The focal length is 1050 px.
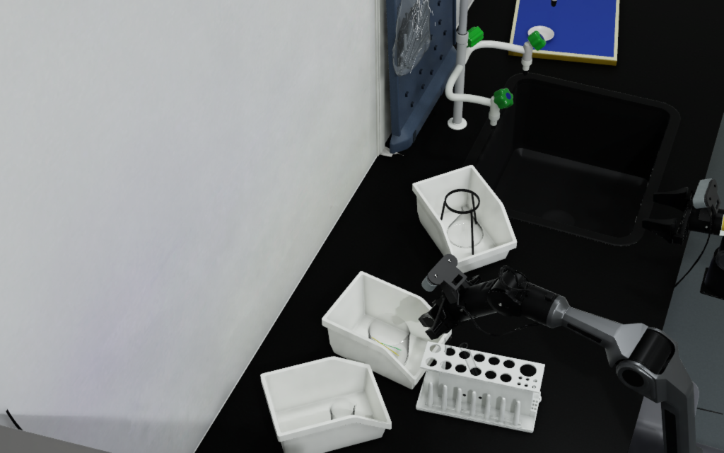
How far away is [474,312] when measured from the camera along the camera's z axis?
73.67 inches

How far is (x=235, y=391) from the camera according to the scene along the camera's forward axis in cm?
216.3

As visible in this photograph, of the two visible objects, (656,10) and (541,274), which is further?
(656,10)

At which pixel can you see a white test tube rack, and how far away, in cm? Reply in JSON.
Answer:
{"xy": [460, 391], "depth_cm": 206.1}

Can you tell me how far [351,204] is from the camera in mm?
2551

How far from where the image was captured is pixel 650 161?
290.7cm

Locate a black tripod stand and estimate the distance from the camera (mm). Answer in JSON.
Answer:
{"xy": [464, 190], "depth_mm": 2398}

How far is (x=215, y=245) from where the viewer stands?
1.901m

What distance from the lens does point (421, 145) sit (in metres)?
2.700

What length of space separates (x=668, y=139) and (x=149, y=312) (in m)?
1.530

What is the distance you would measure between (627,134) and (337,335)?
3.799 feet

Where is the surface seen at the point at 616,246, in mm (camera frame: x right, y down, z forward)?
(588, 47, 2433)

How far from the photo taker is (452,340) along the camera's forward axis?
2.247 meters

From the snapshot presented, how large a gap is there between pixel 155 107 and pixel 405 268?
962 millimetres

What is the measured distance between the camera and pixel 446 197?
7.811ft

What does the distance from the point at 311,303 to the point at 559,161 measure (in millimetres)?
1026

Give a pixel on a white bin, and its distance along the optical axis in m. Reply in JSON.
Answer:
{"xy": [301, 414], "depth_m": 2.117}

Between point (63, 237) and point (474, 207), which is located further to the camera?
point (474, 207)

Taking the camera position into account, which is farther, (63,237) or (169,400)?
(169,400)

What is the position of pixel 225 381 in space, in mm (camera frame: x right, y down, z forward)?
(-274, 311, 2121)
